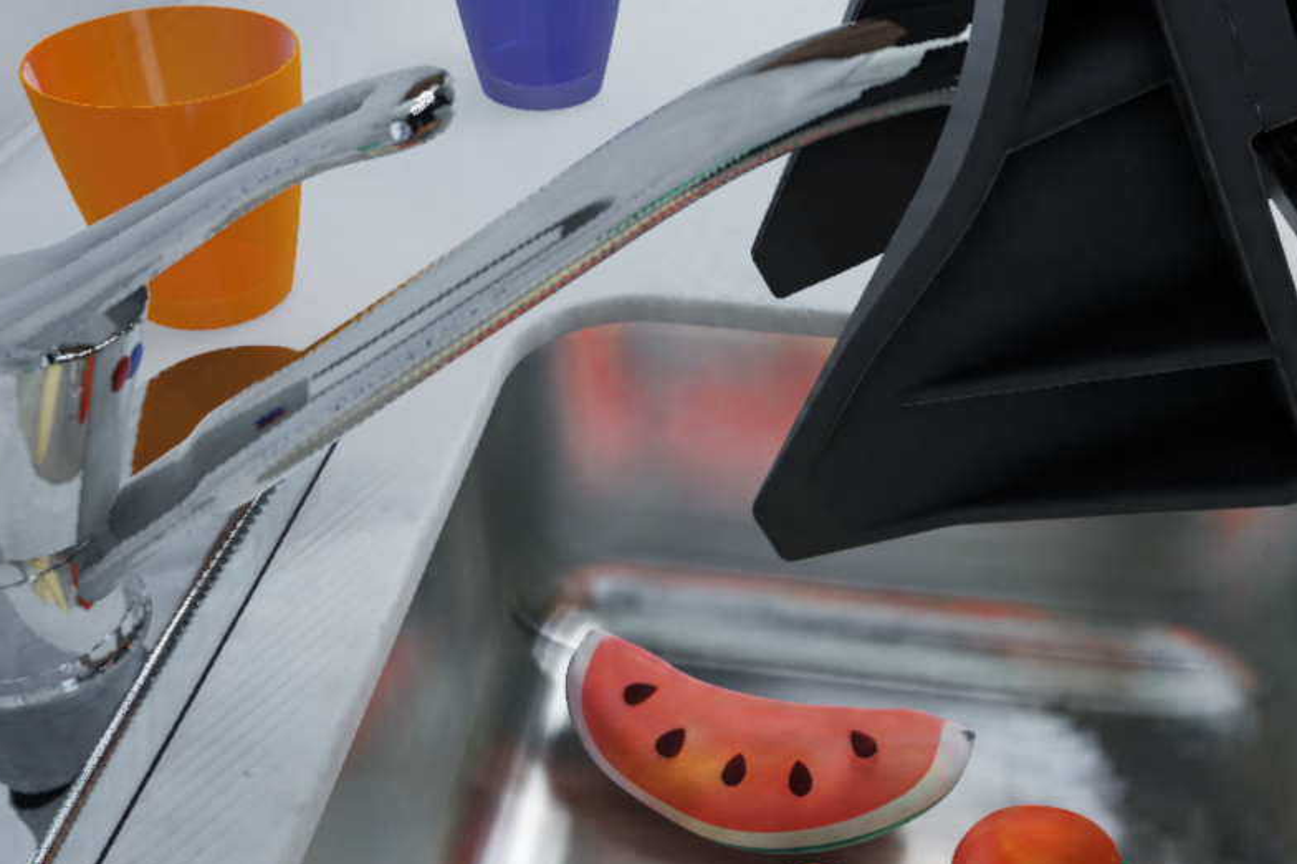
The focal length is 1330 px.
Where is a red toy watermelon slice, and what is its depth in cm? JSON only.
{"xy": [766, 785], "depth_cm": 41.8}
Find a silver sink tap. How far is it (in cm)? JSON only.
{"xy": [540, 242], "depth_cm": 22.6}
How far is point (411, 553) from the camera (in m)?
0.332
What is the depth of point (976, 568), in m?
0.492
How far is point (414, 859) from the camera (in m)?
0.390
